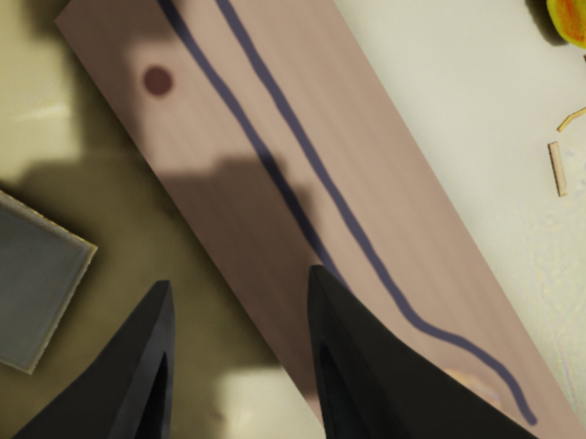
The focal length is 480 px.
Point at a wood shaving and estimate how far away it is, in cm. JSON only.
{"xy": [562, 182], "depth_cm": 16.6}
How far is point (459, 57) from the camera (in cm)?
16.2
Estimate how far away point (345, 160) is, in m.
0.147
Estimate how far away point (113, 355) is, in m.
0.075
